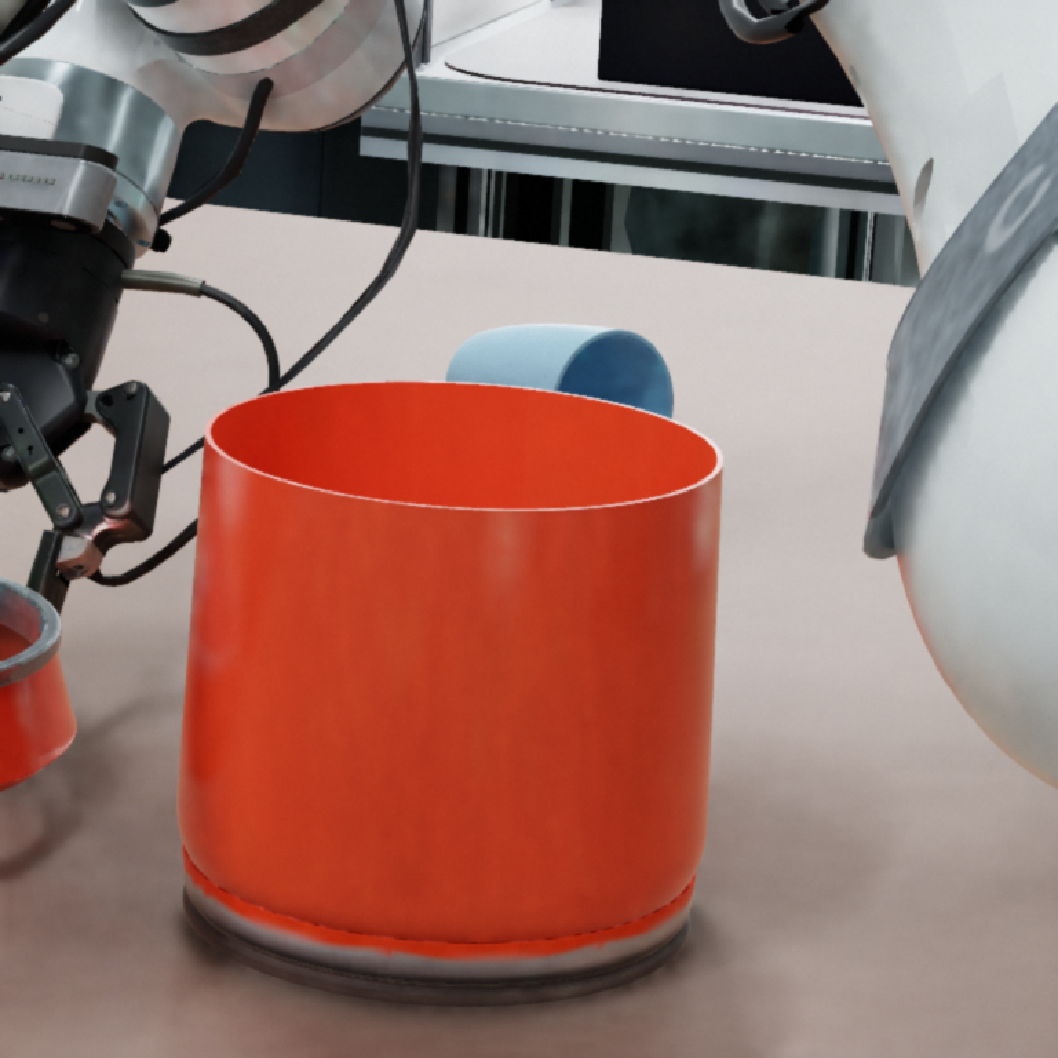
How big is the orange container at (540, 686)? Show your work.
Physical size ≈ 17.8 cm
Edge pixels: (186, 680), (712, 707)
Apparent size = sqrt((712 - 186)^2 + (707 - 680)^2) = 527 px
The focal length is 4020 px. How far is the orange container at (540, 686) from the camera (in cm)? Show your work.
Depth = focal length * physical size / apparent size = 4020 * 17.8 / 527 = 135.8 cm
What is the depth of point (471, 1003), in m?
1.334
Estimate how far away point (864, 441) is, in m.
2.130
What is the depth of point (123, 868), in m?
1.442
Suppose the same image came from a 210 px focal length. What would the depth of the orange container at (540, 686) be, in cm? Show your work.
Depth = focal length * physical size / apparent size = 210 * 17.8 / 527 = 7.1 cm
